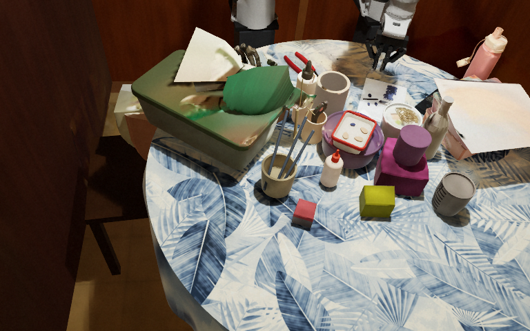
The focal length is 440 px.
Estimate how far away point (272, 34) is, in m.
1.712
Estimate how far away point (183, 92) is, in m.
1.224
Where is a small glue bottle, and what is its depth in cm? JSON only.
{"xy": [330, 174], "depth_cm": 119.0}
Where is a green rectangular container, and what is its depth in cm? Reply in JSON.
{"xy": [197, 110], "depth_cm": 118.2}
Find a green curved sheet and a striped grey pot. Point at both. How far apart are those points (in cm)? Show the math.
Green curved sheet: pixel (246, 87), depth ≈ 115.0 cm
Striped grey pot: pixel (445, 194), depth ≈ 114.5 cm
Difference across the image ≈ 59.2 cm
Depth difference = 115.0 − 114.5 = 0.5 cm
Total distance = √(difference across the image² + depth difference²) = √(59.2² + 0.5²) = 59.2 cm
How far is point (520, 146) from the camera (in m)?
1.199
